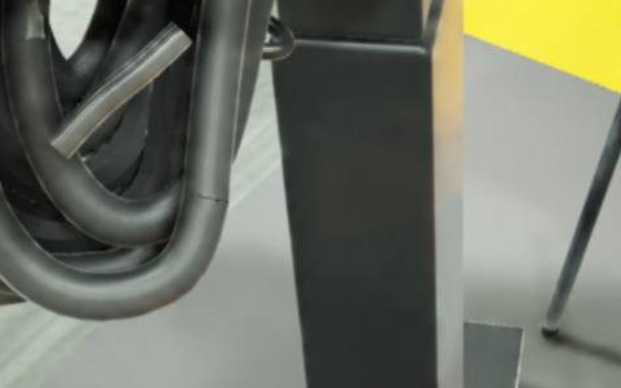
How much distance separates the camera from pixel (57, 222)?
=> 26.8 centimeters.
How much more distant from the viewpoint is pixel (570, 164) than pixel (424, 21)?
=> 77.0 centimeters.
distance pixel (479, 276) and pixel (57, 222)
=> 89.2 centimeters.
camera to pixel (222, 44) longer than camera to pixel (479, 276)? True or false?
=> False.
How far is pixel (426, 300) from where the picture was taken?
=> 52.8 centimeters.
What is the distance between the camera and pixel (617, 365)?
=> 107.0 centimeters.
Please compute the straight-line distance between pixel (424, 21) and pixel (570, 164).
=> 79.0 centimeters.
